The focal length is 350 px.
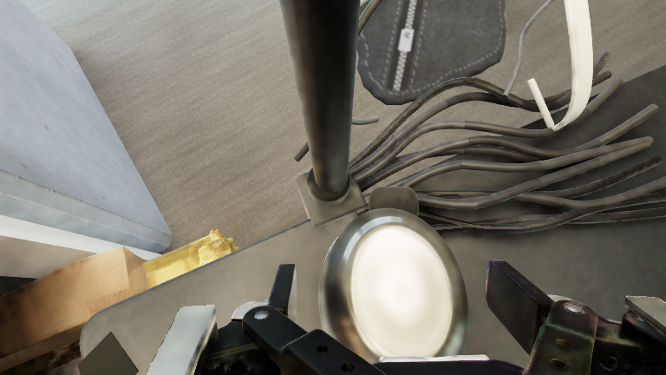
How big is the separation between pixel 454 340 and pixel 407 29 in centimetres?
19.1

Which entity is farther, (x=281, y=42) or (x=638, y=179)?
(x=281, y=42)

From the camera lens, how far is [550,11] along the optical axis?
3.843 feet

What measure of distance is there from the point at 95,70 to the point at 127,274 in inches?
35.11

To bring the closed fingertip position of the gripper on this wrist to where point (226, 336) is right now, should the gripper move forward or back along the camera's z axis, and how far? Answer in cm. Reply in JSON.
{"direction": "back", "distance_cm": 6.2}

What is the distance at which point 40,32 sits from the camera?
0.946 meters

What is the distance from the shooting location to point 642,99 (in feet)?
0.766

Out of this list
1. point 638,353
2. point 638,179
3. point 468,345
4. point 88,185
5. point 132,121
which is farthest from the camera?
point 132,121

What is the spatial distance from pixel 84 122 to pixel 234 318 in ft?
3.088

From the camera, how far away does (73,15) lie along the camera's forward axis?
117.1 centimetres

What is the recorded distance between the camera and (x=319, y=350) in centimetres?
8.8

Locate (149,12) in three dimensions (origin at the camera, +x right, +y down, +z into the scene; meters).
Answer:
(-0.619, -0.590, 1.174)

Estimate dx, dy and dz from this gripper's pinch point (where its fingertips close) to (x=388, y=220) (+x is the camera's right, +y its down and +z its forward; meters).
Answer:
(-0.003, -0.026, -0.022)

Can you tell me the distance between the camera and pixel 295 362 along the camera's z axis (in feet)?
0.282

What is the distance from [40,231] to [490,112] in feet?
3.577

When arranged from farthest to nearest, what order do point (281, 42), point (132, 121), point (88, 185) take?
point (281, 42)
point (132, 121)
point (88, 185)

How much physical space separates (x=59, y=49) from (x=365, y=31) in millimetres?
1166

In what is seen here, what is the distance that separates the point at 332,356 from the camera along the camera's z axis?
8.4cm

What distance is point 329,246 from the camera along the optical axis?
0.670 ft

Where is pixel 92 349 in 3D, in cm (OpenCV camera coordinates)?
(-13.0, 8.7, 18.8)

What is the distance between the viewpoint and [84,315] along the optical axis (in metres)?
0.506

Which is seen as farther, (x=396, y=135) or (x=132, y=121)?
(x=132, y=121)

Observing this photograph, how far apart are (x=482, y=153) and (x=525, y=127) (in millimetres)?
39

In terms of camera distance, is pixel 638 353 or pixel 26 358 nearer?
pixel 638 353

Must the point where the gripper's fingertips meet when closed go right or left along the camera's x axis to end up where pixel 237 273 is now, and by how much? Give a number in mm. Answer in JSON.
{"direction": "left", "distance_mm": 81}

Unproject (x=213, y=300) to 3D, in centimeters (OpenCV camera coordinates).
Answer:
(-6.7, 6.3, 19.5)

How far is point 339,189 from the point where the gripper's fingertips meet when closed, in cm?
5.1
